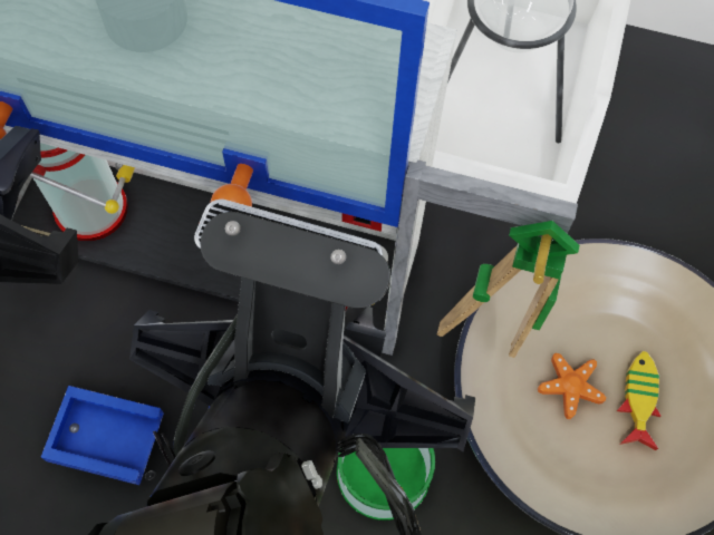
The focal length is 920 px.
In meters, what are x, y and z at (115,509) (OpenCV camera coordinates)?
(-0.171, 0.171, 0.652)

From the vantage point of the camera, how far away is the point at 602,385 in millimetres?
668

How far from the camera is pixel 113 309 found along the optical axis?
71.3cm

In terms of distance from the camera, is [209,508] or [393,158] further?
[393,158]

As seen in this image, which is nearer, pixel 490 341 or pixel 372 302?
pixel 372 302

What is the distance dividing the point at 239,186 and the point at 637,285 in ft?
1.12

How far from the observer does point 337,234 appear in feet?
1.23

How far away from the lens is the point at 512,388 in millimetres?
661

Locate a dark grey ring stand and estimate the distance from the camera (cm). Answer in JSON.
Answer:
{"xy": [478, 22], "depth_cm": 67.4}

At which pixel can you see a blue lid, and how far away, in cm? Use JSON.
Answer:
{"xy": [86, 444], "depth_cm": 64.8}

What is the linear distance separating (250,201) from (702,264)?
0.42m

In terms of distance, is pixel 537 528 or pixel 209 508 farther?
pixel 537 528

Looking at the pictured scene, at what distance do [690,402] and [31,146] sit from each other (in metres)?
0.47

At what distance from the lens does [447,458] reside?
67.1cm

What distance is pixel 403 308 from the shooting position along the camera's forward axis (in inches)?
28.27

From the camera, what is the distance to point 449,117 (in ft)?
2.58

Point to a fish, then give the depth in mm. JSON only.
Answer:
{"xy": [637, 395], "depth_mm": 656}

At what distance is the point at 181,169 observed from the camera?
52.1 centimetres

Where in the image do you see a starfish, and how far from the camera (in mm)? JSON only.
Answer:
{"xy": [568, 386], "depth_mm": 656}

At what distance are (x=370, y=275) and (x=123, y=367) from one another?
1.248ft

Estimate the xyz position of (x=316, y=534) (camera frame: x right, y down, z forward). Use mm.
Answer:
(-14, 94, 326)
